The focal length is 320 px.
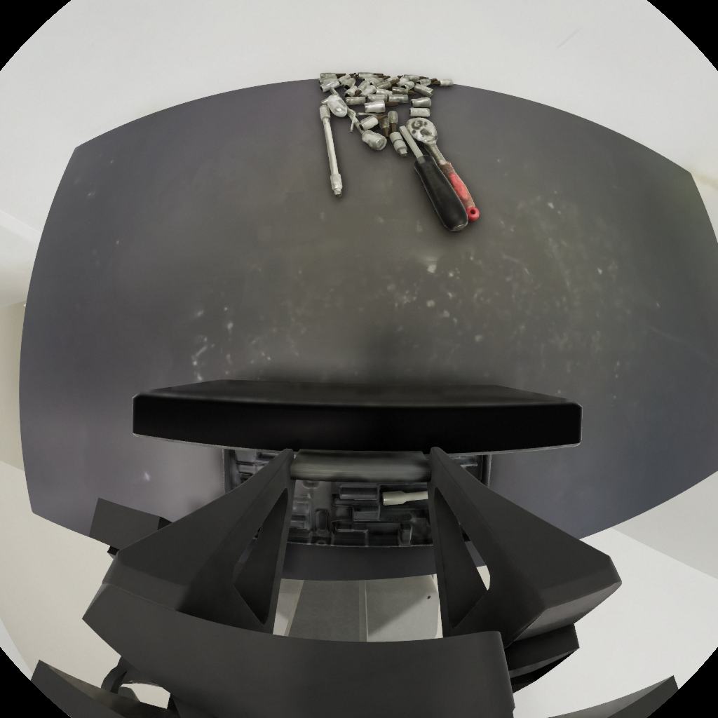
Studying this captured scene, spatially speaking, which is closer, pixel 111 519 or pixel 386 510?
pixel 111 519

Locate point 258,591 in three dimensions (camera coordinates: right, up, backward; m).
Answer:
(-0.032, -0.073, -0.077)

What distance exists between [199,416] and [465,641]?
0.419 feet

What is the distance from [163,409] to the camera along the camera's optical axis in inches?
4.93

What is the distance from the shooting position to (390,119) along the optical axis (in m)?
0.29

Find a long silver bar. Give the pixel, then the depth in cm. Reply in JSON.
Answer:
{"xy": [333, 162], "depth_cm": 28.2}

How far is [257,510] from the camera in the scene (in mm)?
72

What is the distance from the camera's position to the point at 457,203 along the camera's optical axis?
0.855 feet

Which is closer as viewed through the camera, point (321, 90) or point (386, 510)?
point (386, 510)

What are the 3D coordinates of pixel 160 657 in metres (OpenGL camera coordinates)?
(-0.031, -0.046, -0.026)

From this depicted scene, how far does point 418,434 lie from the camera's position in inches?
4.90

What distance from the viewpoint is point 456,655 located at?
3.0 centimetres

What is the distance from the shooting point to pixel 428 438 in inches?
4.89

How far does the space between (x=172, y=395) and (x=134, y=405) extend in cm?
2.2

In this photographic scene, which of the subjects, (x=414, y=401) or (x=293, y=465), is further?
(x=414, y=401)

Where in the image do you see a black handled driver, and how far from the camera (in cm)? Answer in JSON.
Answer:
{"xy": [439, 184], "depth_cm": 26.4}

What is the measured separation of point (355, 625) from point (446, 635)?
16.59 inches

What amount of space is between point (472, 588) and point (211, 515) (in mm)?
79

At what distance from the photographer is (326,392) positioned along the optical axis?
171mm
